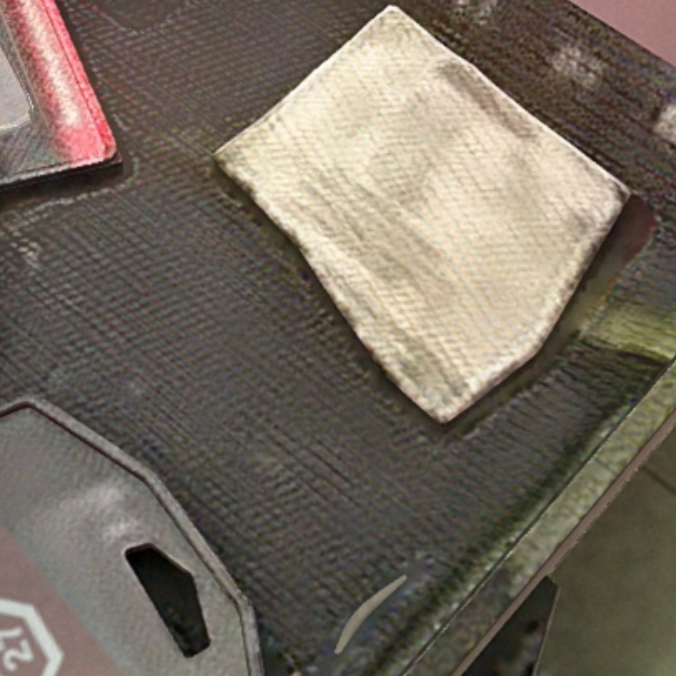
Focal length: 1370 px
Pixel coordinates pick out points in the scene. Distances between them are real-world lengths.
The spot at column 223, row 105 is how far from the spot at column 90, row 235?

51mm

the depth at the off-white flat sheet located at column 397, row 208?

329mm

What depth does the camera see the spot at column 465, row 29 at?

355mm

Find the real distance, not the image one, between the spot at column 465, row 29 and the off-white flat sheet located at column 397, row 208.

59mm

